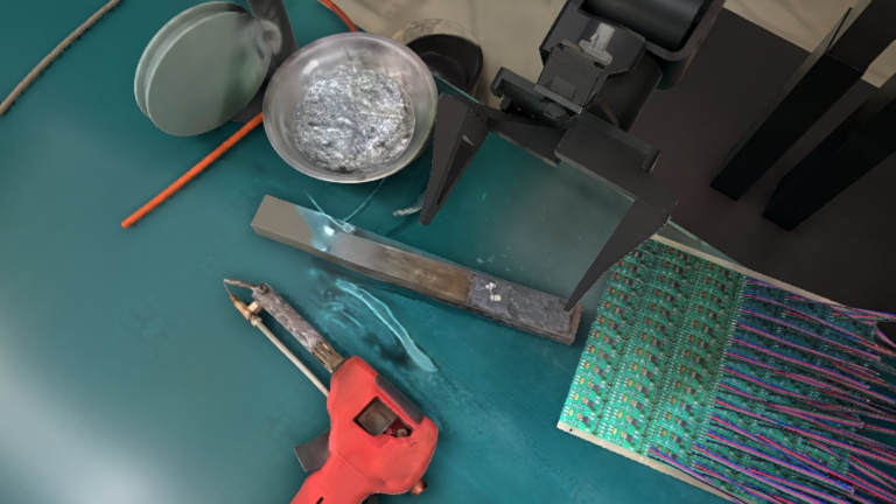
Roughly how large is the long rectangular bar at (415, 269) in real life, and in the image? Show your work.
Actual size ≈ 25.1 cm
Endpoints: (255, 213), (577, 326)
Size in the image = √((577 - 255)² + (326 - 213)²) = 341 px
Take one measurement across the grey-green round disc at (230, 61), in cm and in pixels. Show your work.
Actual size ≈ 12.8 cm
Endpoints: (134, 84), (298, 46)
Size in the image = √((298 - 134)² + (84 - 46)²) = 168 px
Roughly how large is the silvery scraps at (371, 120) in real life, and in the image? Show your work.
Actual size ≈ 9.7 cm
Endpoints: (293, 120), (415, 120)
Size in the image = 415 - 293 = 122 px
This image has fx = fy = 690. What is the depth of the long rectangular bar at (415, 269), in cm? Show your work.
Depth = focal length · actual size / size in the image = 690 · 25.1 / 341 = 50.8 cm
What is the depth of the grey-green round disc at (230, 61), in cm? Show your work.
Depth = focal length · actual size / size in the image = 690 · 12.8 / 168 = 52.6 cm
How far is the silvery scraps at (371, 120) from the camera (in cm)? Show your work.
Depth = focal length · actual size / size in the image = 690 · 9.7 / 122 = 54.9 cm
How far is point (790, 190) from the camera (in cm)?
101.5
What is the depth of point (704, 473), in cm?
46.8
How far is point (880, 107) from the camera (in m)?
0.819
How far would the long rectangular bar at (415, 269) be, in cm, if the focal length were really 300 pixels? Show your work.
Depth = focal length · actual size / size in the image = 300 · 25.1 / 341 = 22.1 cm
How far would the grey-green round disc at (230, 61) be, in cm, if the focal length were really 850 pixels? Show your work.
Depth = focal length · actual size / size in the image = 850 · 12.8 / 168 = 64.8 cm
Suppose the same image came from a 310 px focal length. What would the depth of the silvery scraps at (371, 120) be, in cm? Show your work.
Depth = focal length · actual size / size in the image = 310 · 9.7 / 122 = 24.6 cm
